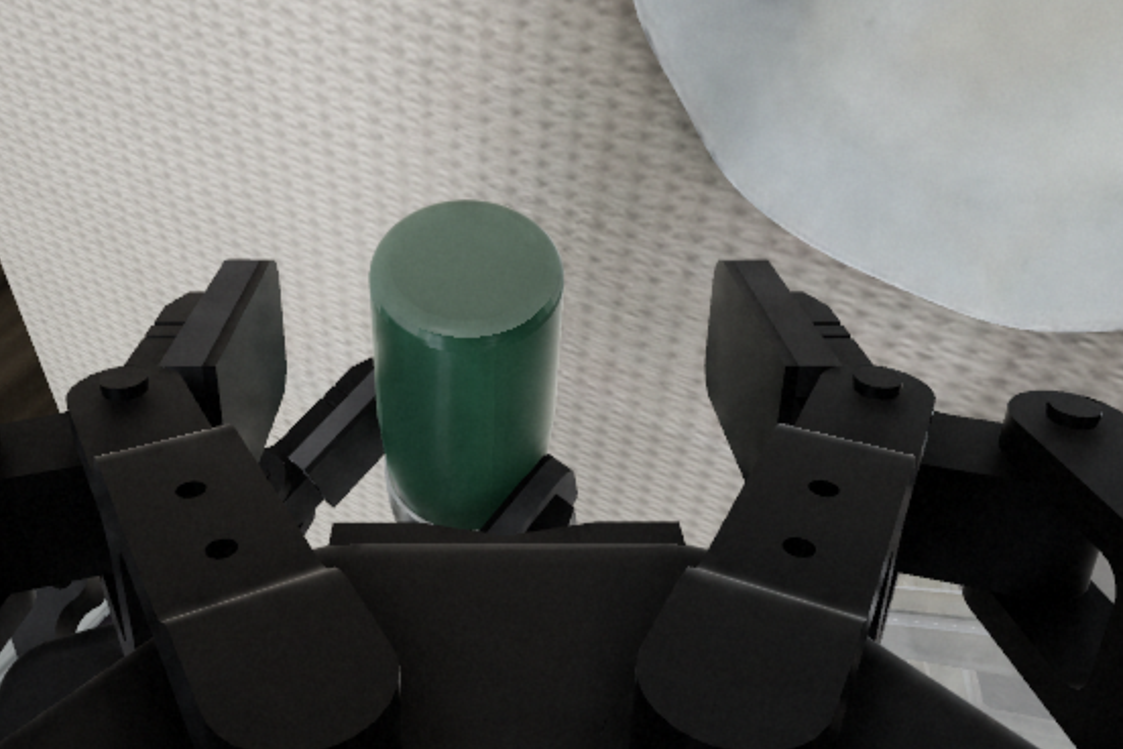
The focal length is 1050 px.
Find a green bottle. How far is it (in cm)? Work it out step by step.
Location: (493, 381)
Edges: (374, 364), (559, 364)
Size in pixels = 559 - 374 = 185 px
Real size ~ 3.6 cm
Distance from the camera = focal length * real size / size in pixels = 1050 * 3.6 / 185 = 20.4 cm
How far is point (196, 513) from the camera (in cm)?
8.3
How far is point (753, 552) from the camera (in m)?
0.079
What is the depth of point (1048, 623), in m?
0.108
